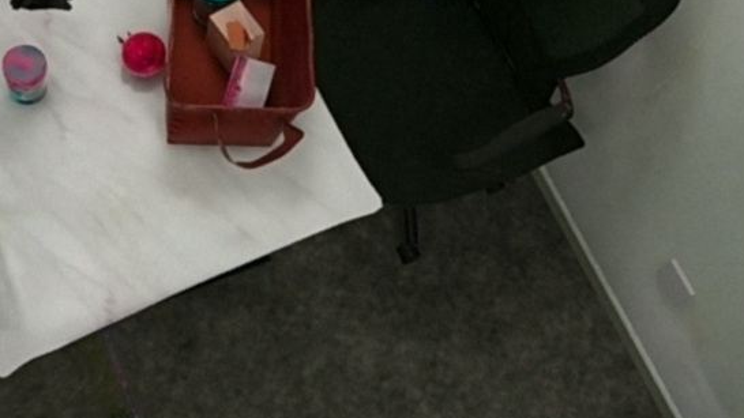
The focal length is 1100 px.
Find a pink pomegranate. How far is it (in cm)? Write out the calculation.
Position in the image: (135, 49)
Opposite edges: (121, 56), (166, 47)
Size in pixels = √((166 - 121)² + (56 - 47)²) = 46 px
Actual size ≈ 8.0 cm
Distance = focal length · actual size / size in pixels = 1100 · 8.0 / 46 = 191.3 cm
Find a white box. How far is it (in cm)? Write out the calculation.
Position in the image: (243, 90)
Opposite edges: (230, 80), (268, 91)
Size in pixels = √((268 - 230)² + (91 - 80)²) = 40 px
Actual size ≈ 6.9 cm
Distance = focal length · actual size / size in pixels = 1100 · 6.9 / 40 = 189.8 cm
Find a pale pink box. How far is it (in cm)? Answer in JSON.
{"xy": [235, 29], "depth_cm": 196.8}
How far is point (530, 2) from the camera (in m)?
2.310
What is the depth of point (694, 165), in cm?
227.4
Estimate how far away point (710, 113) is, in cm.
217.9
